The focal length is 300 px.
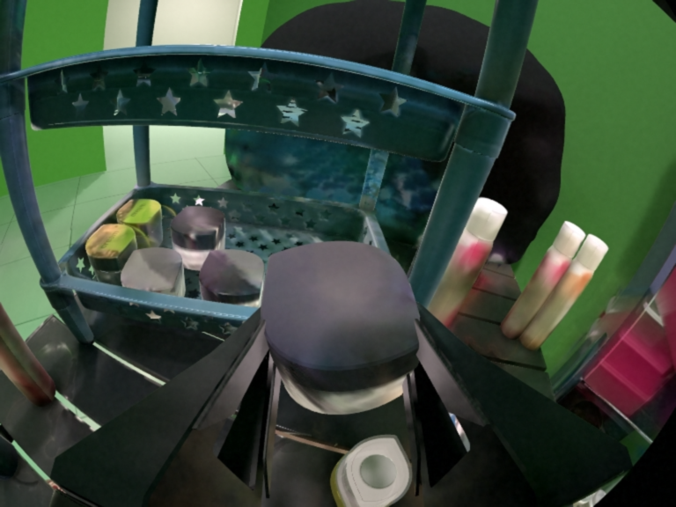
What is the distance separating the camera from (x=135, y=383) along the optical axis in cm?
18.9

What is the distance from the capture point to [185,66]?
105 millimetres

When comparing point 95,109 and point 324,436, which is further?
point 324,436

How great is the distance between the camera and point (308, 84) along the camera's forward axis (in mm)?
116

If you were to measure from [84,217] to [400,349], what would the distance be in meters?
1.68

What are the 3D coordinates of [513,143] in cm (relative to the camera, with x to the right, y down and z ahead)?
(25.3, -15.8, 36.9)

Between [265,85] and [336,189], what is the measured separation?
0.628 feet

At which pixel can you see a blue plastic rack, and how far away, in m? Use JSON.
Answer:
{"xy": [423, 117], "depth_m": 0.128}

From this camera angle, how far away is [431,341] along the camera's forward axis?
0.07m

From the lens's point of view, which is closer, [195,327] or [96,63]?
[96,63]

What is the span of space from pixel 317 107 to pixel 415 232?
1.119 ft

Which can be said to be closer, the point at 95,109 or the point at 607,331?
the point at 95,109

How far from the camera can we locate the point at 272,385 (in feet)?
0.29

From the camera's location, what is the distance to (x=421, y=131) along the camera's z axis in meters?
0.13

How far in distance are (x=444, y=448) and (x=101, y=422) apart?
0.23 m

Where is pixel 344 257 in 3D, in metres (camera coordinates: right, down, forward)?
(0.002, 0.001, 0.108)

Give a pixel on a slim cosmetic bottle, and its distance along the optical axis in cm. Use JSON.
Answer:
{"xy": [557, 304], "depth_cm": 26.8}

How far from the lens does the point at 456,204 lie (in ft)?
0.46

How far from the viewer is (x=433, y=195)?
40.3cm
